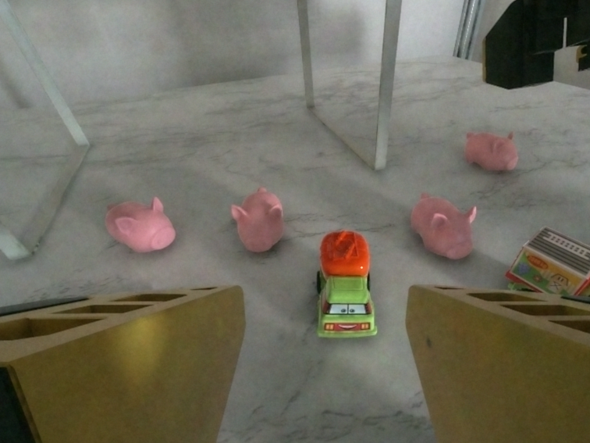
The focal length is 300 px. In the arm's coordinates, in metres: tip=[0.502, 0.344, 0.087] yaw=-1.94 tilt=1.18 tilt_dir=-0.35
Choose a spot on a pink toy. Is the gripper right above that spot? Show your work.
Pink toy: at (158, 228)
Spot straight below the gripper: (331, 400)
Error right in the picture: about -0.115 m
Error up in the picture: about 0.103 m
Picture right, in the arm's axes = (cos(yaw), sin(yaw)) = (cos(-1.94), sin(-1.94)) = (-0.361, -0.933)
Picture up, in the arm's axes = (-sin(yaw), cos(yaw)) = (0.933, -0.361)
Move = error right * picture right + error up * picture up = -0.115 * (-0.361, -0.933) + 0.103 * (0.933, -0.361) = (0.138, 0.070) m
New position = tip + move = (0.502, 0.344) + (0.138, 0.070) = (0.640, 0.414) m
Length of the move = sqrt(0.138^2 + 0.070^2) = 0.155 m
Lined up (within 0.02 m)? 0.155 >= 0.02, so no
